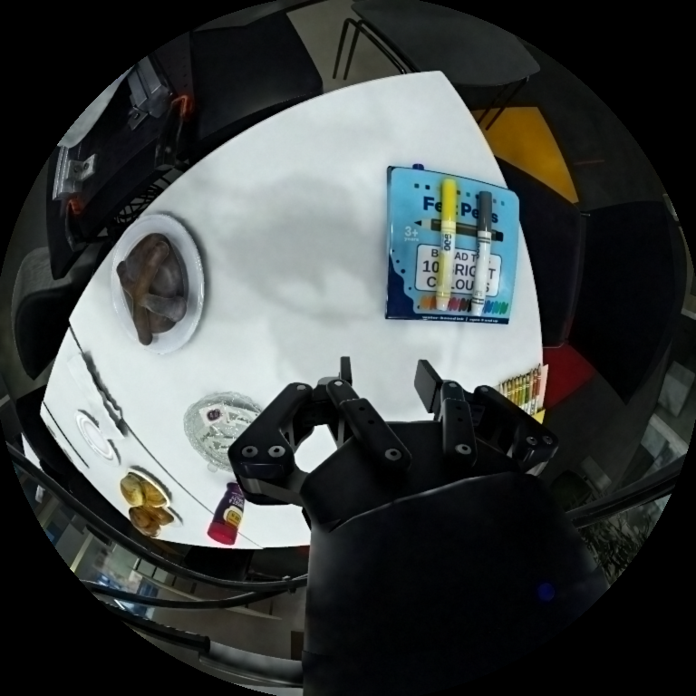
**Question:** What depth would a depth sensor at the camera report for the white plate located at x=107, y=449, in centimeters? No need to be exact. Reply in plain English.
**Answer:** The depth is 38 centimeters.

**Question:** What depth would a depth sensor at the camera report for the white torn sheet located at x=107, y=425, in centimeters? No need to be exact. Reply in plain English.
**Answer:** The depth is 33 centimeters.

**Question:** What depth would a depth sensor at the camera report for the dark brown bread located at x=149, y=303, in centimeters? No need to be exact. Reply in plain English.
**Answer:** The depth is 21 centimeters.

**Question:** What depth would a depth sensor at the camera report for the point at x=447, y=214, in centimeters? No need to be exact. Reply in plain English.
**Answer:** The depth is 20 centimeters.

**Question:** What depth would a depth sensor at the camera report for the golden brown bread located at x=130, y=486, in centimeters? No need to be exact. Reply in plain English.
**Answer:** The depth is 35 centimeters.

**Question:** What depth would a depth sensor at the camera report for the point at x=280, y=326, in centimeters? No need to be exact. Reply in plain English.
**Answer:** The depth is 28 centimeters.

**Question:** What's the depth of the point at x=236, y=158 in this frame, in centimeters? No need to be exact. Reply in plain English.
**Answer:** Roughly 20 centimeters from the viewpoint.

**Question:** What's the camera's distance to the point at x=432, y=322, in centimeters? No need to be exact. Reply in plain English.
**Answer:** I'd estimate 28 centimeters.

